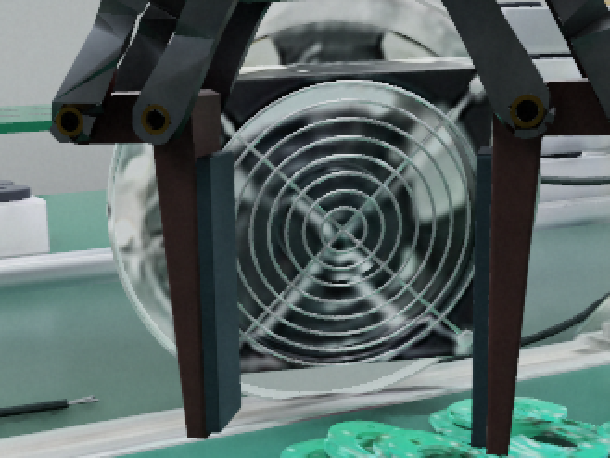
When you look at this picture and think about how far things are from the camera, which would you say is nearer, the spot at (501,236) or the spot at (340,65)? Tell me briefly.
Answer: It's the spot at (501,236).
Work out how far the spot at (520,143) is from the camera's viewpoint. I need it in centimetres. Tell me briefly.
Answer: Approximately 21 cm.
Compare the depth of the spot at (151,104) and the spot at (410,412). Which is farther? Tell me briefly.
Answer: The spot at (410,412) is more distant.
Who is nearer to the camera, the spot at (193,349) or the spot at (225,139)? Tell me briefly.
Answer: It's the spot at (193,349).
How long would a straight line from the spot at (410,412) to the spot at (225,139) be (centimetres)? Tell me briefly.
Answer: It comes to 14 cm.
